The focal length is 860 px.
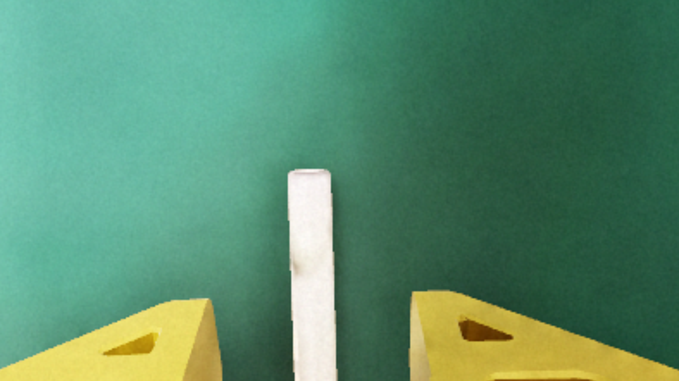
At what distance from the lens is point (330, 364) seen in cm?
11.3

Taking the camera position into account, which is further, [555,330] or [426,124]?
[426,124]

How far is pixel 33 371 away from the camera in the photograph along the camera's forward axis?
76 millimetres

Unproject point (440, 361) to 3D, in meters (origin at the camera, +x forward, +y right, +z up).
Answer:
(0.076, 0.009, -0.015)

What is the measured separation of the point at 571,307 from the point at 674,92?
0.106ft

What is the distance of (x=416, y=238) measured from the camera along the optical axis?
117 millimetres

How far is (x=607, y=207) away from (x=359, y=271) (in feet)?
0.12

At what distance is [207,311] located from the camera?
91 mm

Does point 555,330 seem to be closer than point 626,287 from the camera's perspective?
Yes

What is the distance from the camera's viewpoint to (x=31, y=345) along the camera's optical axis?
0.385ft

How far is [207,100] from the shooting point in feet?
0.38

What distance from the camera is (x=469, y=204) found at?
11.7 centimetres

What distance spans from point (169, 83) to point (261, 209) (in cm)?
2.1

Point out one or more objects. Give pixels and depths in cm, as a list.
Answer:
- thin white sleeve (309,309): 11.2 cm

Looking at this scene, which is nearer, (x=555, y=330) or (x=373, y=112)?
(x=555, y=330)

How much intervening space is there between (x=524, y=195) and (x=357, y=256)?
0.02 metres

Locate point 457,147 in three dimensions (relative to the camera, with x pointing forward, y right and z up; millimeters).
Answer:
(116, 16, 6)

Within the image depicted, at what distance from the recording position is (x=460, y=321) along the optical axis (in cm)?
8.5
